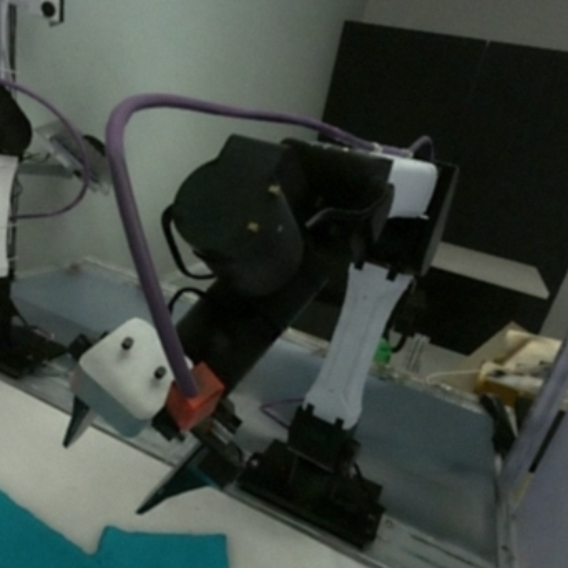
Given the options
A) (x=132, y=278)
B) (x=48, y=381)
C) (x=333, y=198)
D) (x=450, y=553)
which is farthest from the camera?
(x=132, y=278)

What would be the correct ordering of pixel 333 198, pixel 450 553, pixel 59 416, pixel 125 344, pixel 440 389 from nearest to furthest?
pixel 125 344
pixel 333 198
pixel 450 553
pixel 59 416
pixel 440 389

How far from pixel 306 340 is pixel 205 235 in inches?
38.79

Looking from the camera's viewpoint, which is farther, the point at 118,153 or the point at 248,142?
the point at 248,142

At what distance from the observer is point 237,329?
291 mm

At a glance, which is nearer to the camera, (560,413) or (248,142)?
(248,142)

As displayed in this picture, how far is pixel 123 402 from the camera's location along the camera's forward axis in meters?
0.202

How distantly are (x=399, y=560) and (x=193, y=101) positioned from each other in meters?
0.598

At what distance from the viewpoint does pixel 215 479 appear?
25.6 centimetres

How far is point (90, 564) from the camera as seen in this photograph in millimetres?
485

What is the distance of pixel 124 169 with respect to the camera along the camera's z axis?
0.184m

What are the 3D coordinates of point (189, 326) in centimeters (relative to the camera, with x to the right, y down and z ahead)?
(-5.8, 2.6, 29.5)

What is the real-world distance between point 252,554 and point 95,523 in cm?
19.2

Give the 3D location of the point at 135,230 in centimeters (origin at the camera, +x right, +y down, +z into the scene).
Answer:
(-5.4, -1.9, 17.6)

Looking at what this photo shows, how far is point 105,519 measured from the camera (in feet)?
1.855

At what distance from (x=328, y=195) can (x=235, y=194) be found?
0.089 metres

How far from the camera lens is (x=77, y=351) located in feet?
0.853

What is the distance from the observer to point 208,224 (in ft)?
0.794

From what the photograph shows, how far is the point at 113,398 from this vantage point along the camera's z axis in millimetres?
201

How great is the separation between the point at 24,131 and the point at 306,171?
60.1 cm

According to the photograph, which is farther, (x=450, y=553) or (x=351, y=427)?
(x=450, y=553)

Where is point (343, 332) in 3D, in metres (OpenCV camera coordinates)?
(0.069, 0.058, 0.578)

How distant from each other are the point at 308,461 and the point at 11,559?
35.6 cm
